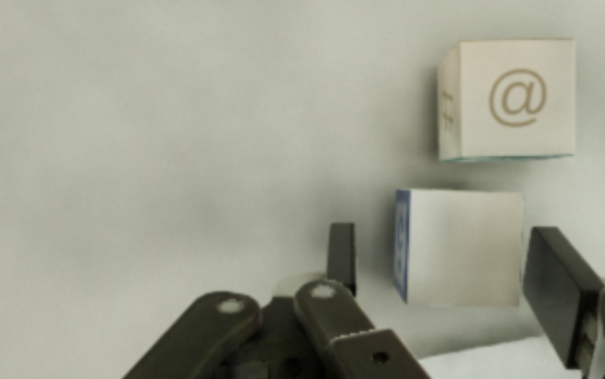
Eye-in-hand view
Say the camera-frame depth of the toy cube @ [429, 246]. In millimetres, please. approx. 151 mm
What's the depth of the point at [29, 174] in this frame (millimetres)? approx. 187 mm
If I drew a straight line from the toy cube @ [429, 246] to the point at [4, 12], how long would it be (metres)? approx. 0.143 m
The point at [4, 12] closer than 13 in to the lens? yes
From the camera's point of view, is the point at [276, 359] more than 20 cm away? no
